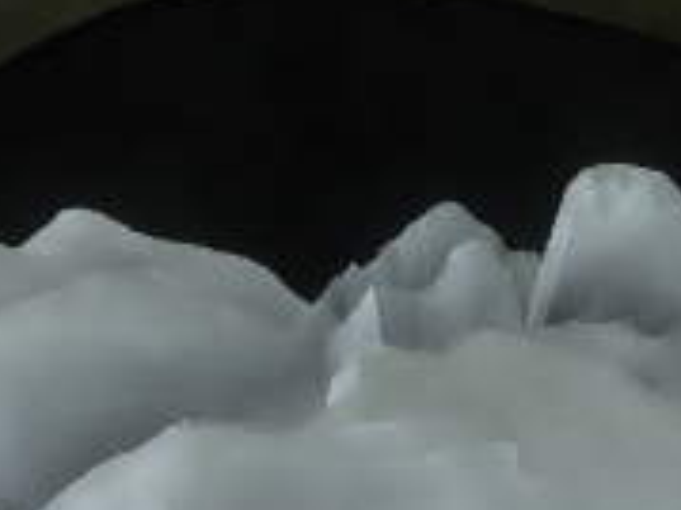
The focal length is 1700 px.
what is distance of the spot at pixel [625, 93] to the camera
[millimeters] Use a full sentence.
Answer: The spot at pixel [625, 93] has a depth from the camera of 139 millimeters.
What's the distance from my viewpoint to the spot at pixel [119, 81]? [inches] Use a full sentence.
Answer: The distance between the lens and the spot at pixel [119, 81] is 5.6 inches.
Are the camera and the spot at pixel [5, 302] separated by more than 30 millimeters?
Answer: yes
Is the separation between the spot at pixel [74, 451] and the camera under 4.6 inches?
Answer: yes
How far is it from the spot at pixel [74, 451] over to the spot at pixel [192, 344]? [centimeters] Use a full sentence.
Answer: The straight-line distance between the spot at pixel [74, 451] and the spot at pixel [192, 344] is 0.6 centimeters.
